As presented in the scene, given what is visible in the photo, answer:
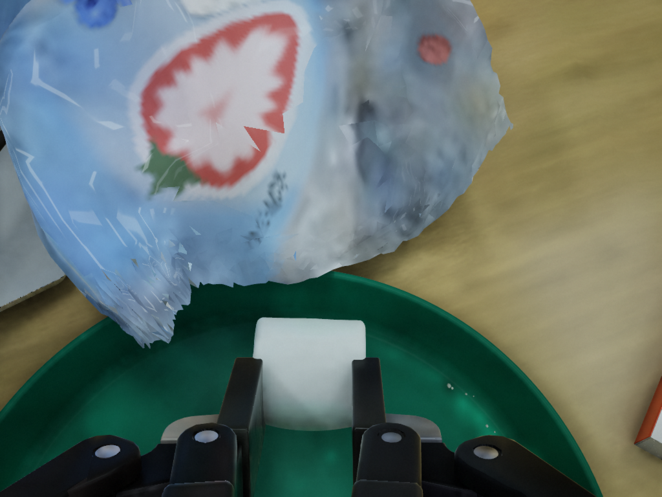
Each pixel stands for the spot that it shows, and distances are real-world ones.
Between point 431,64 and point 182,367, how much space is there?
12.2cm

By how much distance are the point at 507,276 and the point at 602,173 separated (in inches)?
2.26

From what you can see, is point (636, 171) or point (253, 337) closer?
point (253, 337)

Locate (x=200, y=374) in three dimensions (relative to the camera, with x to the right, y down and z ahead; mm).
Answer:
(-41, 40, 233)

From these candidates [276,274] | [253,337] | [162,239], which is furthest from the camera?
[253,337]

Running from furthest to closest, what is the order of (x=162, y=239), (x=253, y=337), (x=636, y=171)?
(x=636, y=171)
(x=253, y=337)
(x=162, y=239)

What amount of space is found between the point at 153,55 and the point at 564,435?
0.152 m

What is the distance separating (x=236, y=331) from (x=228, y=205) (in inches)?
2.19

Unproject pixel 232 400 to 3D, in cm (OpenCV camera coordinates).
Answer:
(-2.2, 3.4, 16.8)

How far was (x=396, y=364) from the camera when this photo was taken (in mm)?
236

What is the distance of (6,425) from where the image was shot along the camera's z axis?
0.689ft

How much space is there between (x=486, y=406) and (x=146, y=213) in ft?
0.394

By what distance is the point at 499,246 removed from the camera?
0.261 metres

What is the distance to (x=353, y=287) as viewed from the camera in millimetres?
231

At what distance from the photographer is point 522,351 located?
24.4cm

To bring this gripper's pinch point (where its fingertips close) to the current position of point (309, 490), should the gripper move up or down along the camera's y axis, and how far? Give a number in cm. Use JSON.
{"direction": "down", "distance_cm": 3.3}

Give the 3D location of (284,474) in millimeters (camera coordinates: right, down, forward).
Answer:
(-14, 67, 221)

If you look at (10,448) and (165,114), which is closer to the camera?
(165,114)

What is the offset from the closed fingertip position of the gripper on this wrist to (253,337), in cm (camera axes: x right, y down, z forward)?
(-1.9, -1.0, 4.4)

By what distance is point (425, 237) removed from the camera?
26.1 cm

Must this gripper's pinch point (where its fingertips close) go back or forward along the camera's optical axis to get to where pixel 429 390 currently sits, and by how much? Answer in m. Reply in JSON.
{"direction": "forward", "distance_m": 0.038}

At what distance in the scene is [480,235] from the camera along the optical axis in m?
0.262

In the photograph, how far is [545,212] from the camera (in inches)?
10.51

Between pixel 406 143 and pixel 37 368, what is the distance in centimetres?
14.1

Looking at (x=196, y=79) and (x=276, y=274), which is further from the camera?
(x=276, y=274)

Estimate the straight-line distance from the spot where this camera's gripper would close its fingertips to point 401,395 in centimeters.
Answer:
4.7

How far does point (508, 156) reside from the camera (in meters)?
0.277
